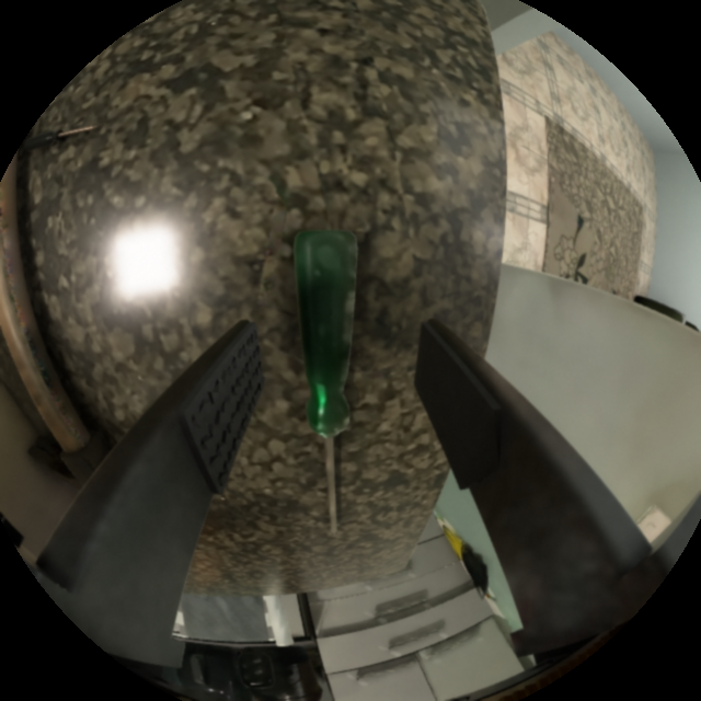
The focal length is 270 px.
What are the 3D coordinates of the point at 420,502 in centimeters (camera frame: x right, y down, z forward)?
(7.4, 16.1, 24.6)

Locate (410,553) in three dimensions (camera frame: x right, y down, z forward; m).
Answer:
(0.091, 0.308, 0.318)

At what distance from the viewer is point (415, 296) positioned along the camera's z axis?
0.486ft

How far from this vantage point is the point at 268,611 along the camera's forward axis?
312 mm

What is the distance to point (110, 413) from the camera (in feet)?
0.410

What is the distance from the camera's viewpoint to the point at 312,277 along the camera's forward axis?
0.104m

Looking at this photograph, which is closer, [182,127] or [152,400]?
[182,127]

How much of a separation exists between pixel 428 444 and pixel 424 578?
1.114m

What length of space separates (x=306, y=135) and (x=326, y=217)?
0.045 metres

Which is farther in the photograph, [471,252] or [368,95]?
[471,252]

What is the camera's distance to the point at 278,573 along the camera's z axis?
0.259m

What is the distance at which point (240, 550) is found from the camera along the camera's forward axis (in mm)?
217

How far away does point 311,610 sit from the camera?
0.691 metres

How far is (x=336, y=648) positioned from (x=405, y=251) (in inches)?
46.75

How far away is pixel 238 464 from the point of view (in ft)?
0.545

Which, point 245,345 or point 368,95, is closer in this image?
point 245,345

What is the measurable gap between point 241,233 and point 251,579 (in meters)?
0.412

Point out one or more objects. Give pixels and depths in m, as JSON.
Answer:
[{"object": "grey drawer", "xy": [397, 597], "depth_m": 0.748}, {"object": "green screwdriver", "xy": [332, 331], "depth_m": 0.117}]
